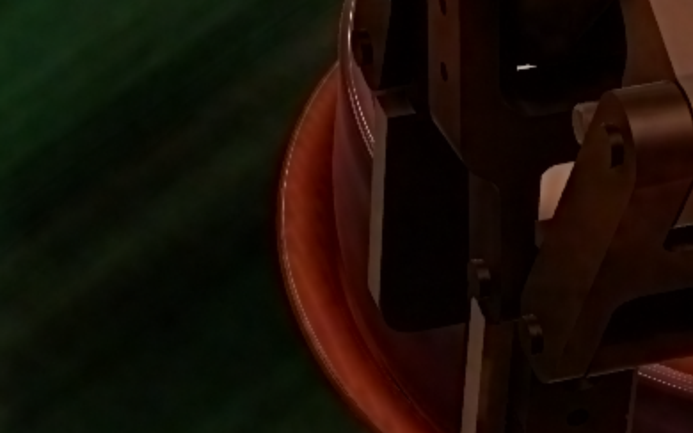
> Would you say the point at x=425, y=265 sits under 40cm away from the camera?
no
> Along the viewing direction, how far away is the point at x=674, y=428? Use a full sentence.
From the look of it, the point at x=674, y=428 is 60.9cm from the camera.
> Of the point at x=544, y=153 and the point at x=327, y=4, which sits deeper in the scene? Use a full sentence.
Between the point at x=544, y=153 and the point at x=327, y=4, the object deeper in the scene is the point at x=327, y=4.
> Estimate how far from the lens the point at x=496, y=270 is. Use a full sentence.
Looking through the camera, the point at x=496, y=270 is about 50.8cm away.
